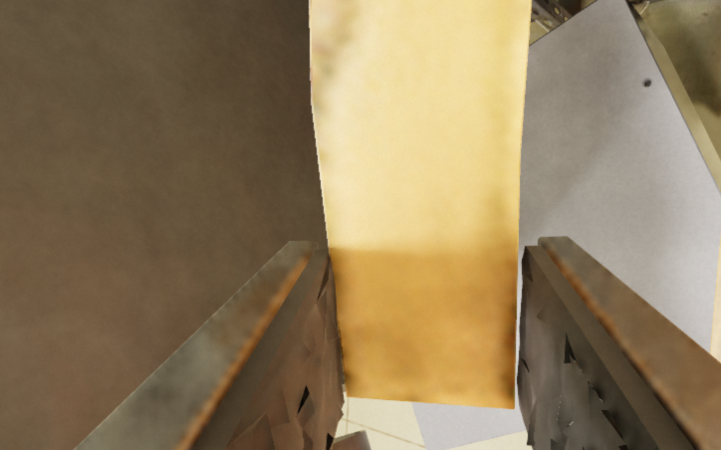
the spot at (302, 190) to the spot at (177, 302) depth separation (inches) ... 3.2
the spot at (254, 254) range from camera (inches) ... 10.2
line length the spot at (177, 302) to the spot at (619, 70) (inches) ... 28.6
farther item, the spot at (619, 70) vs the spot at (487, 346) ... spot at (619, 70)
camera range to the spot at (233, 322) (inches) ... 2.0
